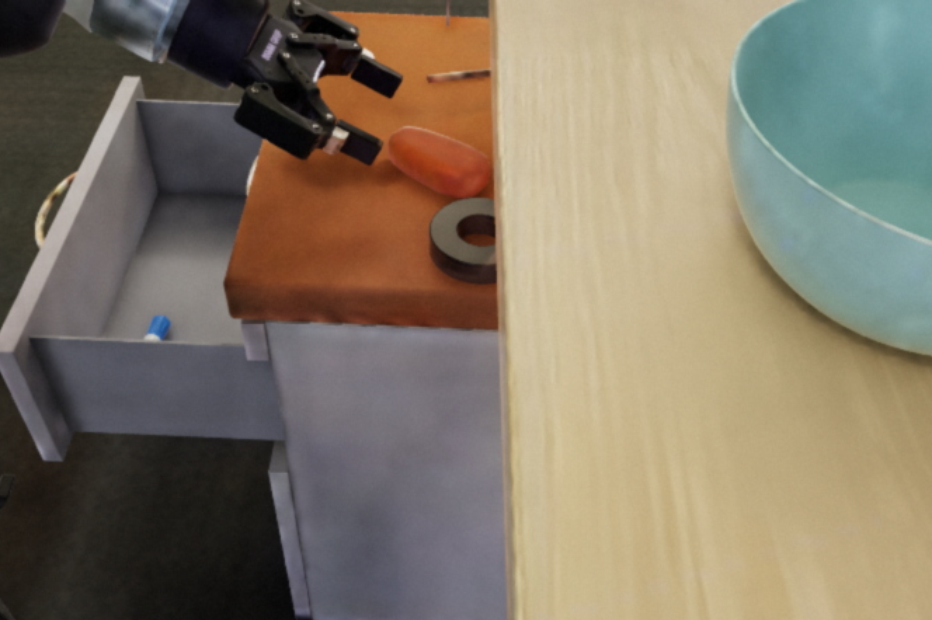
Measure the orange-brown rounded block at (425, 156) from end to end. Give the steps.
True size ≈ 8.7 cm
Edge pixels: (388, 141), (487, 183)
Size in the image = √((487 - 388)² + (183 - 141)²) = 108 px
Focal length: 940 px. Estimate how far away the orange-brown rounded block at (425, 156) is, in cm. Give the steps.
Depth = focal length · true size / size in the image = 940 · 8.7 / 108 = 75.7 cm
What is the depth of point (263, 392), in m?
0.792
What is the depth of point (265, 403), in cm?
80.3
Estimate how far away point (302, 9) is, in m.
0.730
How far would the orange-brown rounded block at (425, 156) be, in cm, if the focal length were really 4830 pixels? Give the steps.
Depth = focal length · true size / size in the image = 4830 · 8.7 / 108 = 389.1 cm
